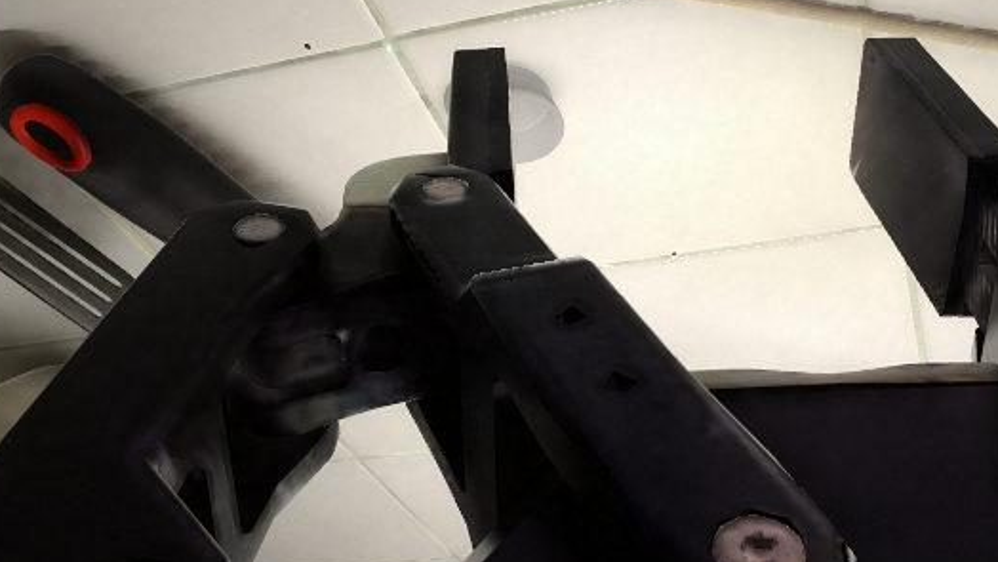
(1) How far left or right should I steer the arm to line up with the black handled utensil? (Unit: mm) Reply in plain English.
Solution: 127 millimeters left, roughly.
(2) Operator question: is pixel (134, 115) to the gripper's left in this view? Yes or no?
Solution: yes
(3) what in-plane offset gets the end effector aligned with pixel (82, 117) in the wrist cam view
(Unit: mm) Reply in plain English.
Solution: Adjust 126 millimeters left and 60 millimeters down.
